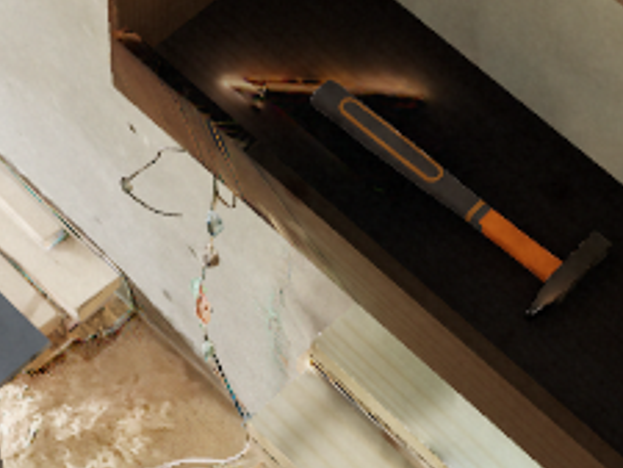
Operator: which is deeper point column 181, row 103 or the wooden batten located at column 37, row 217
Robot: The wooden batten located at column 37, row 217.
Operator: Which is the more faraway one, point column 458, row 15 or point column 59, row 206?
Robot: Point column 59, row 206.
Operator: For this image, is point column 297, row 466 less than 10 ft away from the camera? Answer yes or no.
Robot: Yes.
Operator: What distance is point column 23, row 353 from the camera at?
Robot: Roughly 6.0 ft.
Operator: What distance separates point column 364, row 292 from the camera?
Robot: Roughly 5.0 ft.
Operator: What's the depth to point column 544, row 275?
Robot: Roughly 5.1 ft.
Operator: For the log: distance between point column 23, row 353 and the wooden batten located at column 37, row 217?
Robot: Roughly 3.2 ft.
